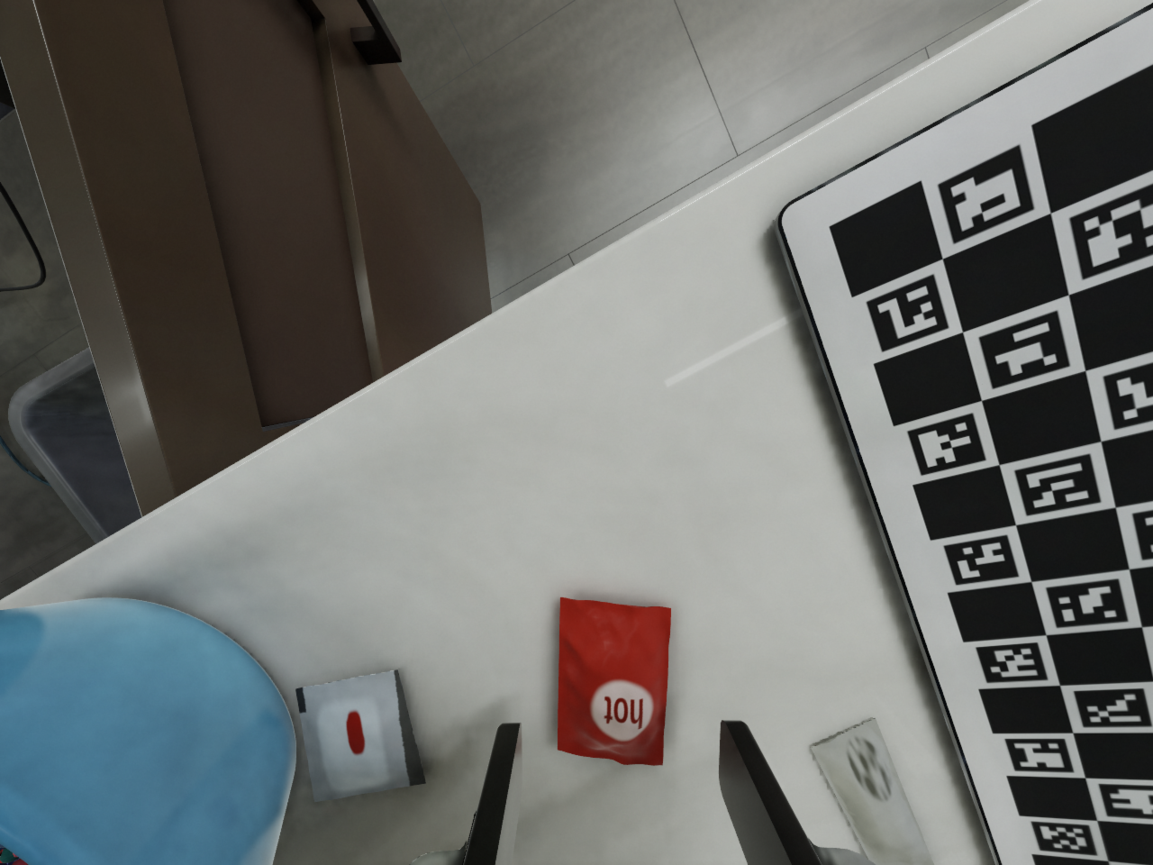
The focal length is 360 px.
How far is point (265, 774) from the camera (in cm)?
11.4
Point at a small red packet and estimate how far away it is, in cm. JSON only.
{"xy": [593, 669], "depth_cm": 11.9}
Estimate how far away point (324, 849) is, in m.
0.151
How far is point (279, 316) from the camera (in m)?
0.248
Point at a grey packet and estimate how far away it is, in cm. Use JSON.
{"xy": [374, 754], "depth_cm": 13.4}
